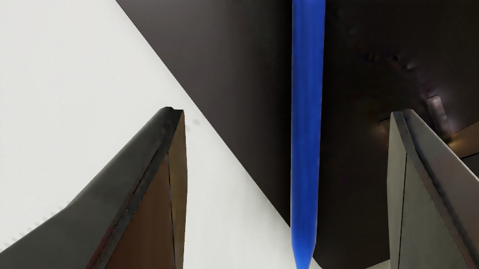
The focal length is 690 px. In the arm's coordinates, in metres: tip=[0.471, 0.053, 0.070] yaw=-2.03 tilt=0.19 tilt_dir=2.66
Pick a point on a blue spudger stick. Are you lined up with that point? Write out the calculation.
Blue spudger stick: pixel (301, 188)
Where the gripper would land: (289, 43)
Error right in the picture: about 0.003 m
Error up in the picture: about -0.032 m
Picture right, in the arm's axes = (cos(yaw), sin(yaw)) = (cos(-2.03), sin(-2.03)) = (-0.443, -0.896)
Picture up, in the arm's axes = (-sin(yaw), cos(yaw)) = (0.896, -0.443)
Move = error right * picture right + error up * picture up = 0.003 * (-0.443, -0.896) + (-0.032) * (0.896, -0.443) = (-0.030, 0.011) m
Target = tip + move = (0.471, 0.053) + (-0.030, 0.011) = (0.441, 0.064) m
Length of the move = sqrt((-0.030)^2 + 0.011^2) = 0.032 m
Lined up (within 0.02 m)? 0.032 >= 0.02, so no
